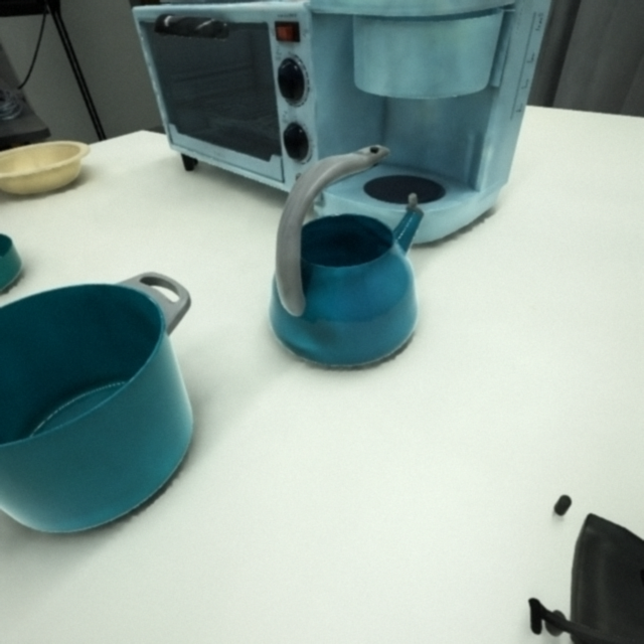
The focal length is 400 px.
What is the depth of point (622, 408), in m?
0.257
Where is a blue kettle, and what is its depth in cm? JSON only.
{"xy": [327, 282], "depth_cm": 26.5}
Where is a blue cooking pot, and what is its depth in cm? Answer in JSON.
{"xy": [94, 440], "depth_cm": 17.2}
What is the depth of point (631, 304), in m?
0.336
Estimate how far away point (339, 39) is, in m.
0.371
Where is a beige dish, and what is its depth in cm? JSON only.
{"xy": [20, 162], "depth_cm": 62.9}
